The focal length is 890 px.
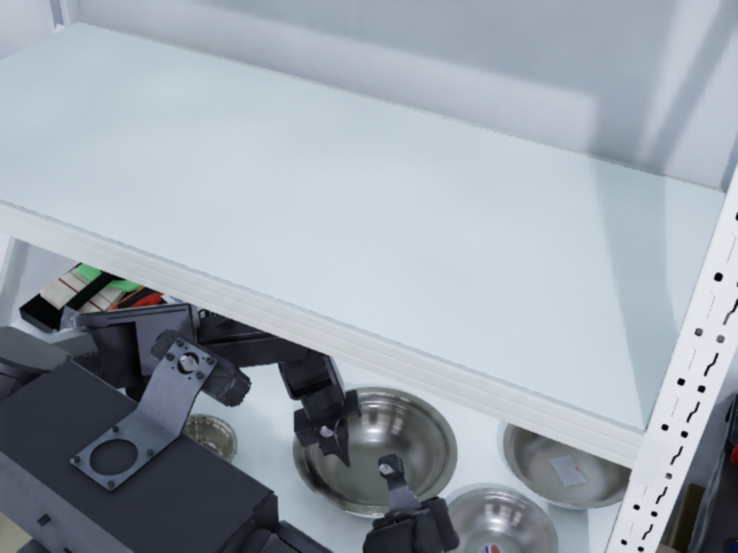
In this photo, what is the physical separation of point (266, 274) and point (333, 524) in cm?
48.7

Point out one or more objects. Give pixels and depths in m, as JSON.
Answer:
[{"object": "steel bowl", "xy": [434, 490], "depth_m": 1.295}]

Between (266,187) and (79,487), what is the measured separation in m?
0.54

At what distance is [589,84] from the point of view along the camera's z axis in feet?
4.03

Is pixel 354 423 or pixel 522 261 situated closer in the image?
pixel 522 261

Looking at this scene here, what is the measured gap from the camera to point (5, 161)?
1.19 metres

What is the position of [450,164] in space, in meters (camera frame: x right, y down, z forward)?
(0.113, -0.155, 1.230)

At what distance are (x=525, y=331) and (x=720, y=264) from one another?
0.917ft

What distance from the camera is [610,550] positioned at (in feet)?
3.15

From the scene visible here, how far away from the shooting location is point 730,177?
3.964 ft

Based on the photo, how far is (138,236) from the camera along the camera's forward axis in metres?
1.07

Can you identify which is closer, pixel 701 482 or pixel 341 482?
pixel 341 482

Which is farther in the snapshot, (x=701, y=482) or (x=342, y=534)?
(x=701, y=482)

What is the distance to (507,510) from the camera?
1328 millimetres

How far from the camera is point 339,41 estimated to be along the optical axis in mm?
1375

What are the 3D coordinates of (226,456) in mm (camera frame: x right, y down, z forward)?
(-227, 287, 1411)

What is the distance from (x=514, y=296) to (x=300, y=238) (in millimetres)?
268

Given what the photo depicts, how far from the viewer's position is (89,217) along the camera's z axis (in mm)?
1099
